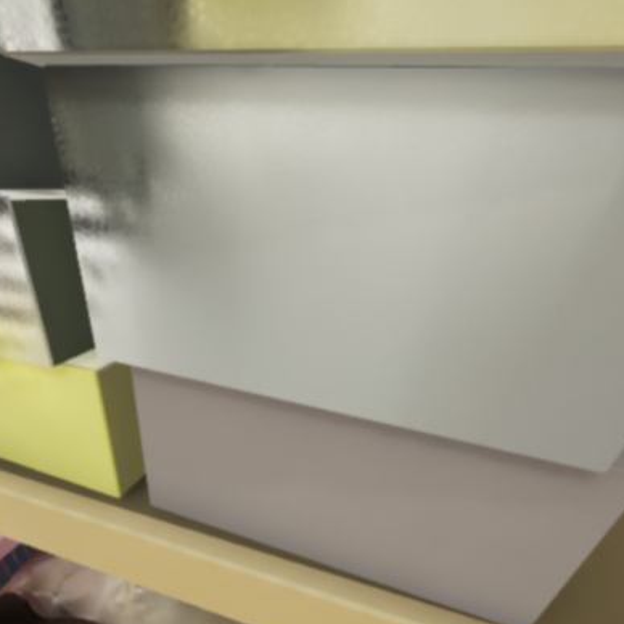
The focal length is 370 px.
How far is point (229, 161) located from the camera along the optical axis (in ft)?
0.15

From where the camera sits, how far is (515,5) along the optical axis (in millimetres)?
36

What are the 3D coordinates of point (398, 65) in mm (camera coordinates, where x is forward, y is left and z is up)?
(42, -7, 19)

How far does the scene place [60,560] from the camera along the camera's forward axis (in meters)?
0.21

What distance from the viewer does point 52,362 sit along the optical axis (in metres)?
0.06

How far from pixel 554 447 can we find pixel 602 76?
0.03m

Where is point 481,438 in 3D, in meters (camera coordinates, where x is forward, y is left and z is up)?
(0.044, -0.020, -0.016)

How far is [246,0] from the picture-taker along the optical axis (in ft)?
0.13

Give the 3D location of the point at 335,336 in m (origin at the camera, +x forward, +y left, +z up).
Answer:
(0.046, -0.002, -0.004)

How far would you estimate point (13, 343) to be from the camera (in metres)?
0.06

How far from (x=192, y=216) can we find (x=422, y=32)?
0.03 m

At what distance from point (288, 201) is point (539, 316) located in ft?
0.09

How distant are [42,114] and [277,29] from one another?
4.6 centimetres

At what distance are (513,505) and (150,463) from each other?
0.06 m

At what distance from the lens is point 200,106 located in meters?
0.05

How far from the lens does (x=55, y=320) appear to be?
0.06 m

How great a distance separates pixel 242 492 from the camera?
59mm
